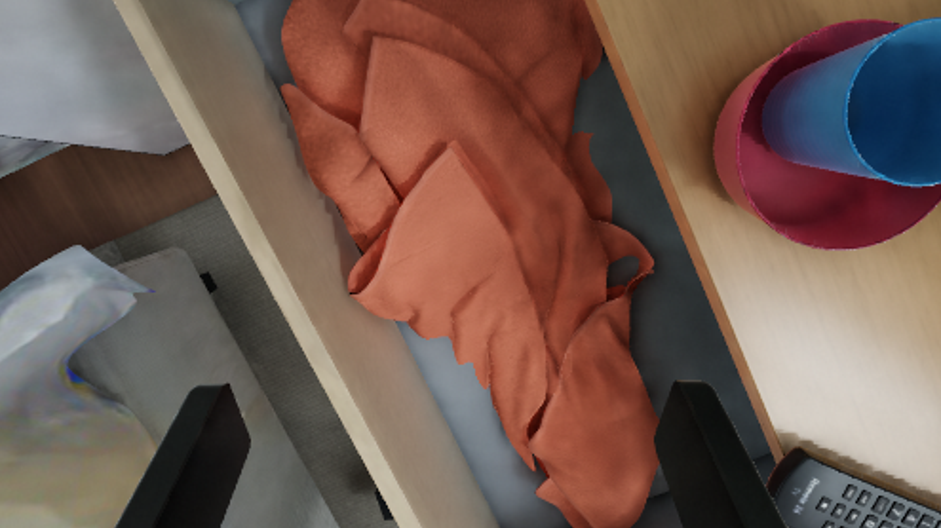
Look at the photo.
how far r the fingers from the blue cup at <852, 99>
In inches, please. Round it. Answer in JSON.
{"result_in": 12}
Under 22 inches from my fingertips to the orange cloth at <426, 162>? Answer in JSON.
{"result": true}
What lateral correction lines the TCP up with the spot at <329, 287> (inches)? Round it. Answer in JSON. Use signs: + is right.
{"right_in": -4}
